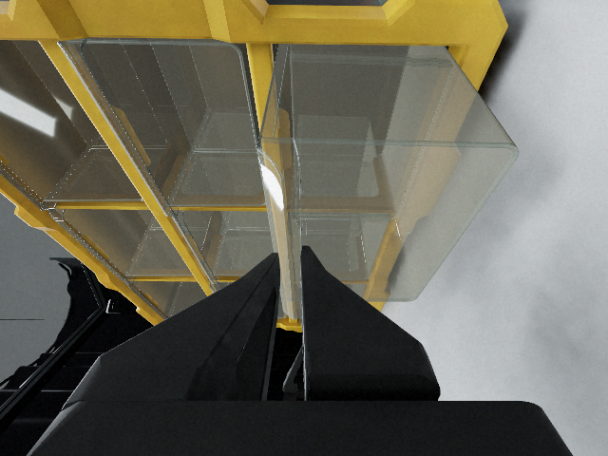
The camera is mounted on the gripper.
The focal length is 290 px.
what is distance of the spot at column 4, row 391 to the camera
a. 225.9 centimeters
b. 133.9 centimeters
b
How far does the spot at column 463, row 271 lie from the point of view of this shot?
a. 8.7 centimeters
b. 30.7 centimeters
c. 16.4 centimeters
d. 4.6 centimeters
c
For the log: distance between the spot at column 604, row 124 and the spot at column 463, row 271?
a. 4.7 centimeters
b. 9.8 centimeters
b
